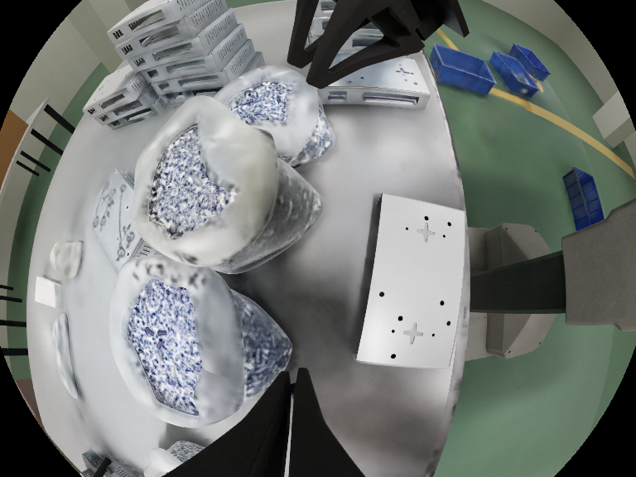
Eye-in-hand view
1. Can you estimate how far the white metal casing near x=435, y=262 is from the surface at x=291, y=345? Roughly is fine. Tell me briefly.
It comes to 5 inches.
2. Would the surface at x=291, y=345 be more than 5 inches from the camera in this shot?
yes
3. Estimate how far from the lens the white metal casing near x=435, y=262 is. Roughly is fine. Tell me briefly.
The camera is 7 inches from the white metal casing near x=435, y=262.
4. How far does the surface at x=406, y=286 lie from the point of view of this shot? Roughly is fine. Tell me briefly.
6 inches or so.
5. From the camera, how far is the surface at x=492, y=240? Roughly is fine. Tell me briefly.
I'd say 27 inches.
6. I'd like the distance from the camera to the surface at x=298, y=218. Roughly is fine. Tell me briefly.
7 inches, roughly.
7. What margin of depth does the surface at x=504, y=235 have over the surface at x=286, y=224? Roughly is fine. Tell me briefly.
18 inches behind.
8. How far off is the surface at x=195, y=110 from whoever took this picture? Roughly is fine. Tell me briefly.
The surface at x=195, y=110 sits about 6 inches away.
